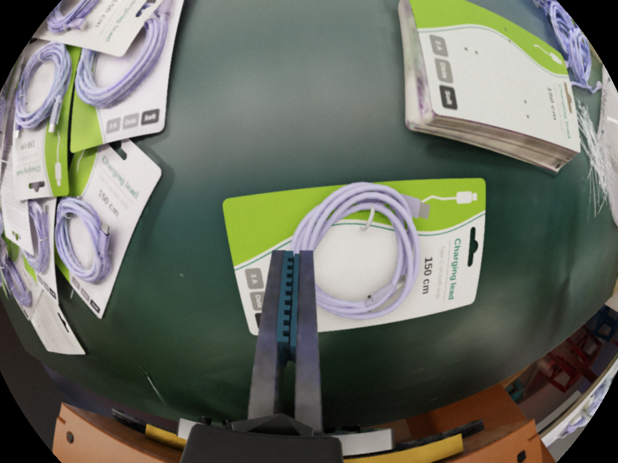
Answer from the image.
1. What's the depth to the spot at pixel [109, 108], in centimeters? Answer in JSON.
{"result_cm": 11.1}
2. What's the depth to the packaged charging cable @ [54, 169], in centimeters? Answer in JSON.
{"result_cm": 11.0}
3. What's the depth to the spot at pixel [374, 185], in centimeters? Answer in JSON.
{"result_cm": 12.9}
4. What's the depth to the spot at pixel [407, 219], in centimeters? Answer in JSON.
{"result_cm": 12.8}
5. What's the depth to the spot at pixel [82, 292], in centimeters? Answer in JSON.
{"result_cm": 15.4}
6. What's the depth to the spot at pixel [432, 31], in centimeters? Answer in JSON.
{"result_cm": 8.7}
